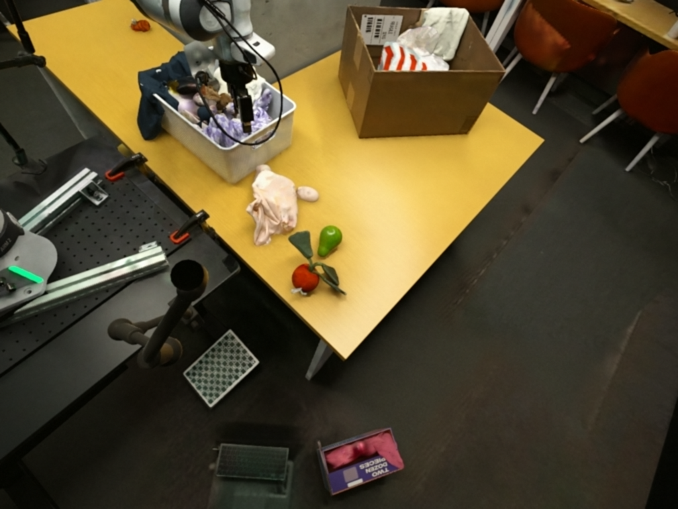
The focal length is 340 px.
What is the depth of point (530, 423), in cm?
160.5
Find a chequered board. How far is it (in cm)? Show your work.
Location: (215, 362)
Opposite edges: (195, 391), (246, 344)
Size in pixels = sqrt((246 - 195)**2 + (391 - 344)**2) = 69 px
Physical size ~ 27.4 cm
Depth = focal length * physical size / size in pixels = 340 * 27.4 / 69 = 135.0 cm
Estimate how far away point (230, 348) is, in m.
1.445
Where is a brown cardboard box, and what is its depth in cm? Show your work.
Location: (436, 105)
Opposite edges: (338, 71), (501, 79)
Size in pixels = sqrt((501 - 338)**2 + (79 - 71)**2) = 163 px
Physical size ~ 59.1 cm
Depth = focal length * physical size / size in pixels = 340 * 59.1 / 163 = 123.3 cm
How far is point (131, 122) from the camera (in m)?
1.129
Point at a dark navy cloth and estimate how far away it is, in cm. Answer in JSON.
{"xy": [148, 107], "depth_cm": 102.1}
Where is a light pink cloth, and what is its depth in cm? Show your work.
Location: (283, 209)
Opposite edges: (255, 245), (289, 179)
Size in pixels = sqrt((289 - 255)**2 + (245 - 179)**2) = 74 px
Physical size ~ 21.8 cm
Depth = focal length * physical size / size in pixels = 340 * 21.8 / 74 = 100.2 cm
